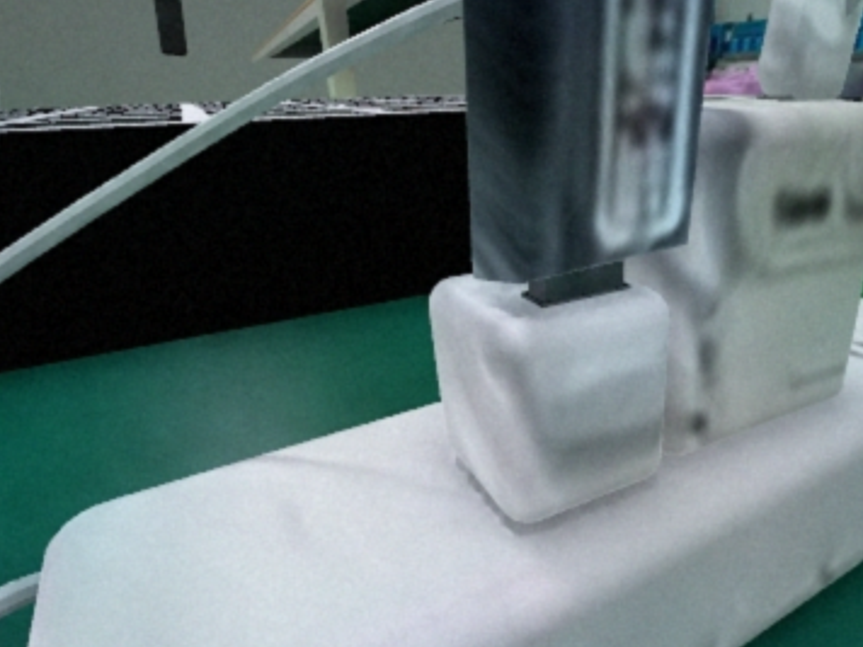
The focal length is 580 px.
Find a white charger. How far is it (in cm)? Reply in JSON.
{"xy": [570, 384], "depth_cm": 7.1}
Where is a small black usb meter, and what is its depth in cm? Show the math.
Pixel: (619, 32)
Endpoints: (466, 90), (703, 90)
Span in the image = 703 - 466 = 237 px
True span: about 2.6 cm
Distance from the camera = focal length * true span / span in the image = 580 * 2.6 / 237 = 6.4 cm
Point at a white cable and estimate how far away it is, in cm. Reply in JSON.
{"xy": [321, 71], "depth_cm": 10.9}
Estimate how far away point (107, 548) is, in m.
0.079
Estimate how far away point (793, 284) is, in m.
0.089
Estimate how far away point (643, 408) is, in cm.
7.9
